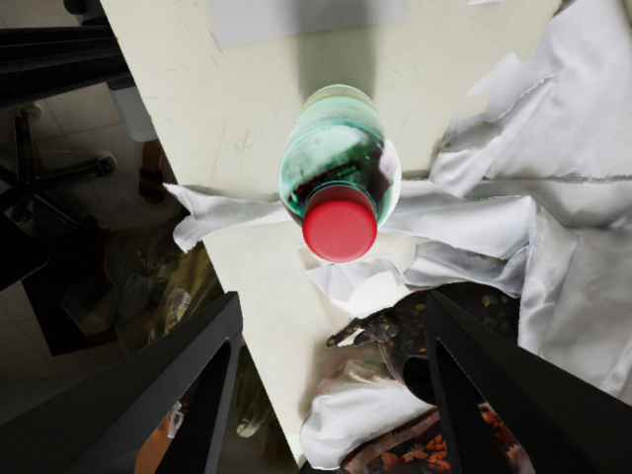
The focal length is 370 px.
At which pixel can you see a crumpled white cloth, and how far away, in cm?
(325, 434), 49.8 cm

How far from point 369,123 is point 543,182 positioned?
0.758 ft

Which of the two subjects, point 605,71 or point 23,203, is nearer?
point 605,71

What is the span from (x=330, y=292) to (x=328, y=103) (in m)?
0.236

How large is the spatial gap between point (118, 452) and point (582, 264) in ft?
1.267

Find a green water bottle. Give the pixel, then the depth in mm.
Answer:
[328, 156], 165 mm

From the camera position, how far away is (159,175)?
1321 mm

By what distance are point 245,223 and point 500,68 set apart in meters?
0.258

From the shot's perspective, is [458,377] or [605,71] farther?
[605,71]

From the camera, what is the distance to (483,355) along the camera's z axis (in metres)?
0.073

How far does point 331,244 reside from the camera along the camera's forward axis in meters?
0.152

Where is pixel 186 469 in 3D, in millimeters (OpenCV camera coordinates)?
(-31, 56, 89)

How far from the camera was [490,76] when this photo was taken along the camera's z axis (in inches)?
11.97

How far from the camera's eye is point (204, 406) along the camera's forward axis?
0.321 feet

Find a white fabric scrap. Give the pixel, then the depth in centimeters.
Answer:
(338,282), 40.6 centimeters

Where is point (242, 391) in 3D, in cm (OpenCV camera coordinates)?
(-17.3, 36.4, 87.3)

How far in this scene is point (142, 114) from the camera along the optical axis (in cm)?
105.2

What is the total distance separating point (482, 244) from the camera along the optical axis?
0.361m

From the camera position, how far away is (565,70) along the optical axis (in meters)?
0.293
